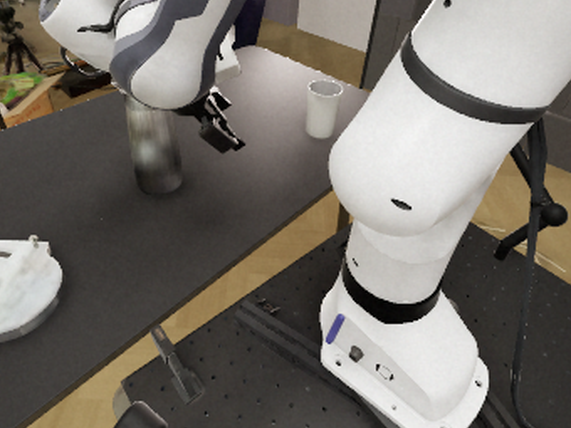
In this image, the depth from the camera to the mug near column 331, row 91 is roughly 954 mm.
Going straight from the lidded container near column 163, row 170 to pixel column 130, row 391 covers 374 mm.
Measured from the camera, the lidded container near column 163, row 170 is 761 mm away.
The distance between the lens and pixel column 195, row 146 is 926 mm.
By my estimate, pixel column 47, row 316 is 612 mm from the camera.
